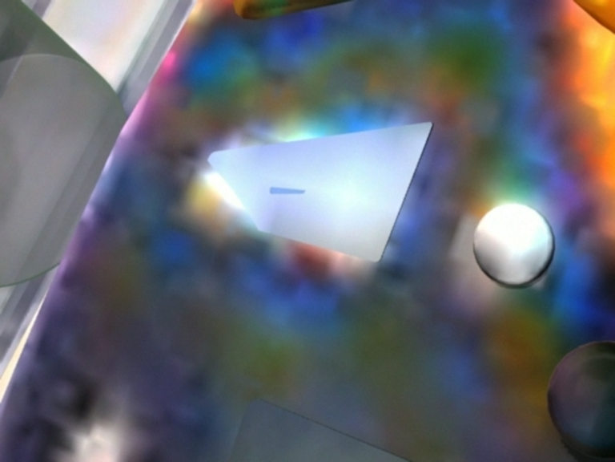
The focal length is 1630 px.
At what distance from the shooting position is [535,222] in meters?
0.276

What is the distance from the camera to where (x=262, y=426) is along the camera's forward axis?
29.2cm

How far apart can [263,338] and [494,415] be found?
0.145 ft

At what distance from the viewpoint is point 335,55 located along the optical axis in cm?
29.3

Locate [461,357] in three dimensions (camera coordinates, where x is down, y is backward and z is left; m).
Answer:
(0.022, -0.281, -0.026)

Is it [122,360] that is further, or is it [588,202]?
[122,360]

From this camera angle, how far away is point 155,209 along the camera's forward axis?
0.303 meters

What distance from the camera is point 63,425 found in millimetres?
306

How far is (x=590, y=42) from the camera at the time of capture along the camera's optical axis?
27.8 cm

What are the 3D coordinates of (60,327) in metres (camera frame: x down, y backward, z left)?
(0.018, -0.308, 0.047)

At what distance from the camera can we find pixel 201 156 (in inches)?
11.85

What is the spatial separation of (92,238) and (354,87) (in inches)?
2.28

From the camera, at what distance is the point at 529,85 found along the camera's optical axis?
0.920ft

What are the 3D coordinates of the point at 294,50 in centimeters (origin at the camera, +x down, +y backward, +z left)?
(-3.3, -29.6, 0.2)

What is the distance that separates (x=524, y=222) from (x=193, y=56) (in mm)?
71

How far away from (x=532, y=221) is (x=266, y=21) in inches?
2.48

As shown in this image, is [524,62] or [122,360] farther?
[122,360]

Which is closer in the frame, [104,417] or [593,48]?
[593,48]

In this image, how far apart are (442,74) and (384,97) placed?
0.037 ft

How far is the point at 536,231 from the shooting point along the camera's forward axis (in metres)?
0.275

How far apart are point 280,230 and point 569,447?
0.210 feet
